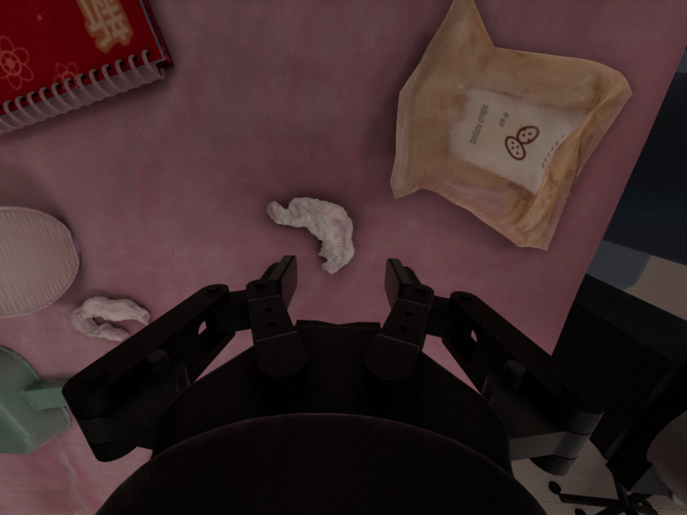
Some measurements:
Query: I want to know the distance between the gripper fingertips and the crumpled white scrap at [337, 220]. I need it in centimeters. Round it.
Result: ~4 cm
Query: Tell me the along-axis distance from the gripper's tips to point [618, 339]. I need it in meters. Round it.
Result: ~0.10 m
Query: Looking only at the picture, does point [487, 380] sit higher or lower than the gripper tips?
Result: Lower
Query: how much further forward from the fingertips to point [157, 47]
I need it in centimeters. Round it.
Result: ~4 cm
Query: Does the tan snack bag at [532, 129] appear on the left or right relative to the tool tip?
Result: Right
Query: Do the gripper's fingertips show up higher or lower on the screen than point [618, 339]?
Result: Higher
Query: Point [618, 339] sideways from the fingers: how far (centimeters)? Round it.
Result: 32 cm to the right
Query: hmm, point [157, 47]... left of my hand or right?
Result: Left
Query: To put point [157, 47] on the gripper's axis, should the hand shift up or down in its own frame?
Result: Up
